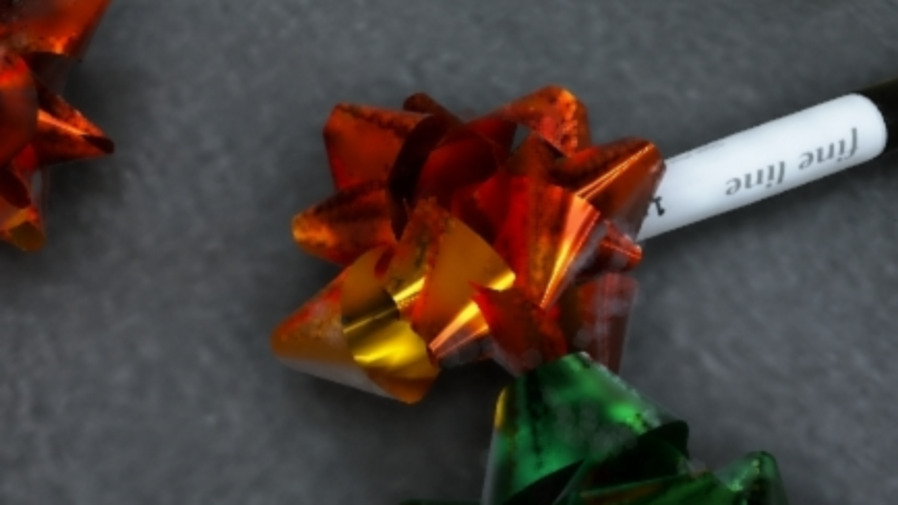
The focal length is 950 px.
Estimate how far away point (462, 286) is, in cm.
12.2
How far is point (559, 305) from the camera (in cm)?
12.0
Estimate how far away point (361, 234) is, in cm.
13.1
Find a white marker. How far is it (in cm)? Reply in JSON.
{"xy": [743, 176], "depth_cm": 15.6}
